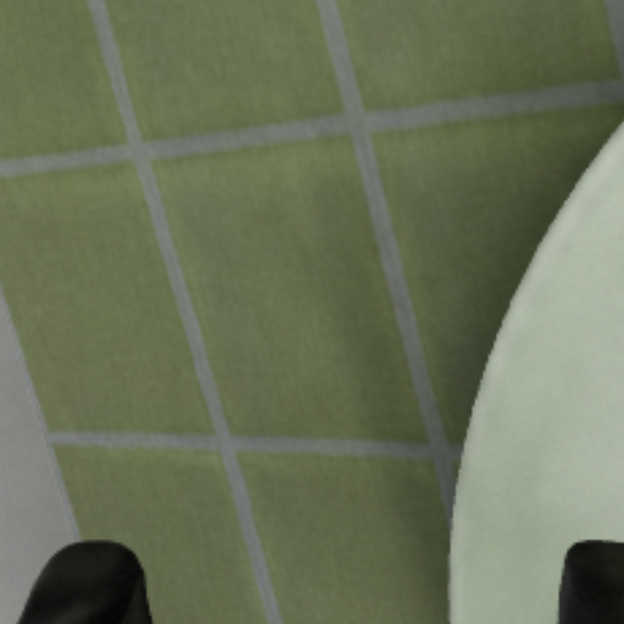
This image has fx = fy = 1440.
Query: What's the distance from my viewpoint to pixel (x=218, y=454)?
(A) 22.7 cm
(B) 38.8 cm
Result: A
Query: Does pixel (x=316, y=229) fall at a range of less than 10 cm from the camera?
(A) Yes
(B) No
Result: B
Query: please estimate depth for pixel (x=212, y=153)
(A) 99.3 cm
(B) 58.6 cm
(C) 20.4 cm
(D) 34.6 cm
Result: C
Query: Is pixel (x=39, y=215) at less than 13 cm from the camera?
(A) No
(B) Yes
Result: A
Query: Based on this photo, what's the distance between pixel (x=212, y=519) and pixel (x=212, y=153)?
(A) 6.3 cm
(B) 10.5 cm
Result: A
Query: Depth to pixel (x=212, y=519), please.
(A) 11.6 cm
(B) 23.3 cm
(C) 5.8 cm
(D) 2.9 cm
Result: B
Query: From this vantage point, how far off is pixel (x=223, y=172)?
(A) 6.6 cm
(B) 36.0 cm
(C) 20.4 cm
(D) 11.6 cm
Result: C
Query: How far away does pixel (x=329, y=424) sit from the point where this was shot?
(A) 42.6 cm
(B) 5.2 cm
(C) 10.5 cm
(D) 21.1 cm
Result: D
